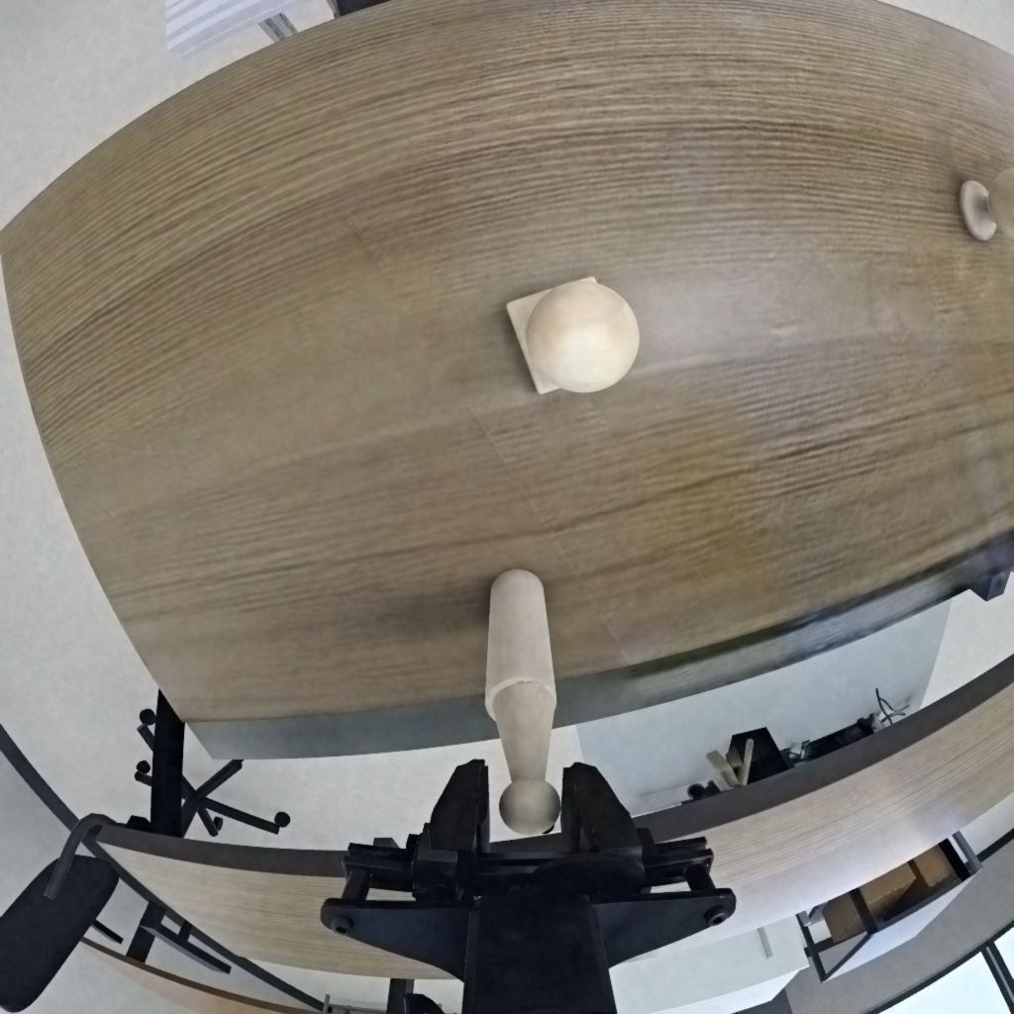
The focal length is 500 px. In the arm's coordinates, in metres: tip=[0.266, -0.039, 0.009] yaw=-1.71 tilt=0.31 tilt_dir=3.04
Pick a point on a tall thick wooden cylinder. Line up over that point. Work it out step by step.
Tall thick wooden cylinder: pixel (528, 647)
Going straight down, the gripper lands at: (521, 708)
Gap right in the image ≈ 0.003 m
Gap up in the image ≈ 0.016 m
Image right, in the arm's axes = (cos(yaw), sin(yaw)) = (cos(-1.71), sin(-1.71)) = (-0.139, -0.990)
Image up, in the arm's axes = (-sin(yaw), cos(yaw)) = (0.990, -0.139)
Move = gap right * image right + gap up * image up = 0.003 * (-0.139, -0.990) + 0.016 * (0.990, -0.139) = (0.015, -0.005) m
Target = tip + move = (0.266, -0.039) + (0.015, -0.005) = (0.281, -0.044) m
Distance to move = sqrt(0.015^2 + (-0.005)^2) = 0.016 m
Already lined up (within 0.02 m)? 0.016 < 0.02, so yes
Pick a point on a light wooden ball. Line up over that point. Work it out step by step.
Light wooden ball: pixel (560, 346)
Going straight down, the gripper lands at: (521, 708)
Gap right in the image ≈ 0.011 m
Gap up in the image ≈ 0.136 m
Image right, in the arm's axes = (cos(yaw), sin(yaw)) = (cos(-1.71), sin(-1.71)) = (-0.139, -0.990)
Image up, in the arm's axes = (-sin(yaw), cos(yaw)) = (0.990, -0.139)
Move = gap right * image right + gap up * image up = 0.011 * (-0.139, -0.990) + 0.136 * (0.990, -0.139) = (0.133, -0.030) m
Target = tip + move = (0.266, -0.039) + (0.133, -0.030) = (0.399, -0.069) m
Distance to move = sqrt(0.133^2 + (-0.030)^2) = 0.136 m
Already lined up (within 0.02 m)? 0.136 >= 0.02, so no
